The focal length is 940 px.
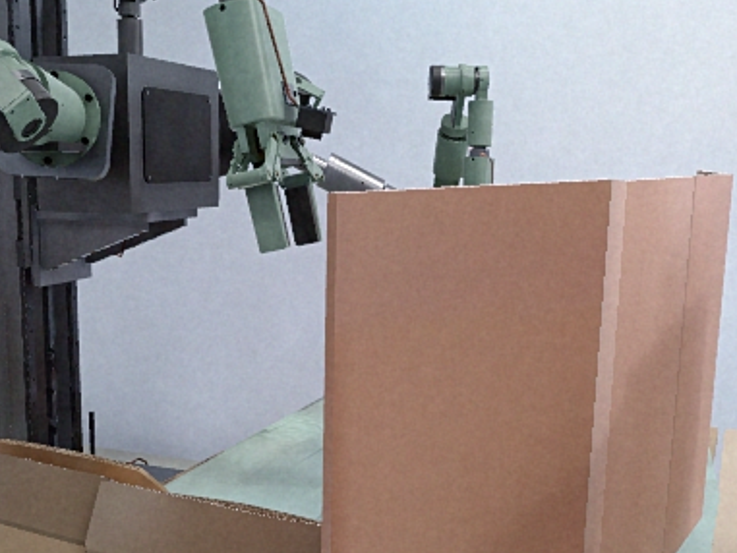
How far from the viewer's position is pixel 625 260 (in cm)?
74.1

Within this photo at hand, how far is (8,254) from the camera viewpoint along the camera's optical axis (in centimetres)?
148.6

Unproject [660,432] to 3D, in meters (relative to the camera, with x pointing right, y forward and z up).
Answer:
(0.285, 0.931, -0.153)

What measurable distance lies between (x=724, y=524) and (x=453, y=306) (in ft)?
2.508

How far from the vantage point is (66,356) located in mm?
1616

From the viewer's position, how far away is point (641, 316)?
80.7 centimetres

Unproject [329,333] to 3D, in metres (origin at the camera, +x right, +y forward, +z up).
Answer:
(-0.021, 0.514, -0.031)

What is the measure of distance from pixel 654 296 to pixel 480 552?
13.59 inches

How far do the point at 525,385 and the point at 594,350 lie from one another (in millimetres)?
70

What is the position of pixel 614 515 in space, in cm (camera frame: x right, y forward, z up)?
(20.5, 78.9, -20.0)

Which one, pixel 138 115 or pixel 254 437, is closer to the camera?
pixel 138 115

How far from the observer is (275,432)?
1517 mm

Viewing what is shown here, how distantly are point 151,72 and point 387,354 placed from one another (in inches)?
37.56

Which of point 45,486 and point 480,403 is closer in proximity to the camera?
point 480,403

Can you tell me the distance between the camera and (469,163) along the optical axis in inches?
67.25

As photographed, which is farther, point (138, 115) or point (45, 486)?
point (138, 115)

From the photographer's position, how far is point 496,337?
58.9 centimetres

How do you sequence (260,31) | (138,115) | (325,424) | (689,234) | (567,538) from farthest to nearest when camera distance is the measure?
(138,115) → (689,234) → (260,31) → (567,538) → (325,424)

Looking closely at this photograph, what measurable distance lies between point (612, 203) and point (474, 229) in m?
0.128

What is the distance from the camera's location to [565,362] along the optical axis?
2.077ft

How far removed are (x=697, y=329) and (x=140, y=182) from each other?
776 millimetres

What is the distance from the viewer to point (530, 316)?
60.6cm

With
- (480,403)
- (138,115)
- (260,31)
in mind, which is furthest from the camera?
(138,115)
